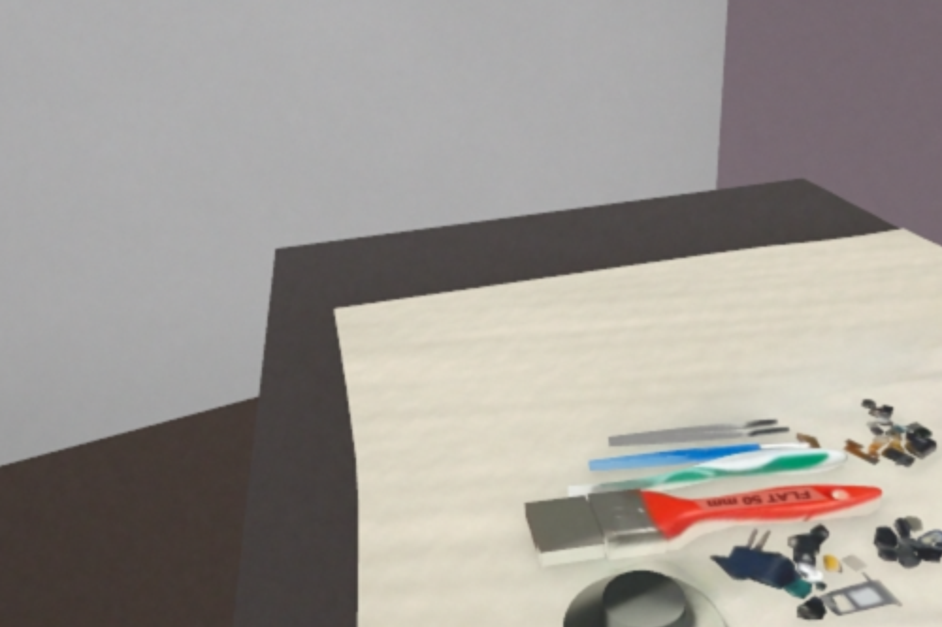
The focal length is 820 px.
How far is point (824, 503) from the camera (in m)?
0.477
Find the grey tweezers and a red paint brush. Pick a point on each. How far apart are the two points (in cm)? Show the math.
Grey tweezers: pixel (665, 437), depth ≈ 56.0 cm
Red paint brush: pixel (664, 530), depth ≈ 46.6 cm
Gap in the image plane ≈ 5.3 cm
Depth gap = 56.0 − 46.6 = 9.4 cm
Straight-line distance = √(gap in the image plane² + depth gap²) = √(5.3² + 9.4²) = 10.8 cm
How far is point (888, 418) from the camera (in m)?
0.567
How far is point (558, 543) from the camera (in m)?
0.464
